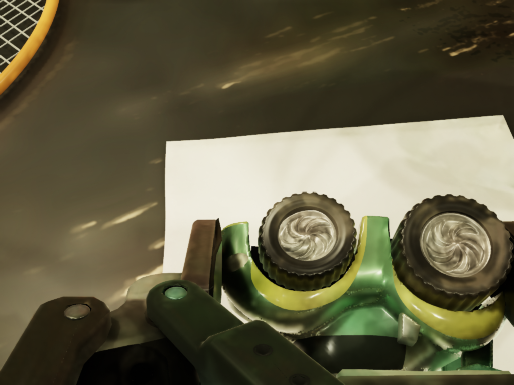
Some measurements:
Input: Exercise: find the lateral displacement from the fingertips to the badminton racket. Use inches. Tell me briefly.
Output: That's 5.8 in to the left.
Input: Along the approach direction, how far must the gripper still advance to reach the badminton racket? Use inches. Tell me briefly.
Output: 7.4 in along the approach axis.
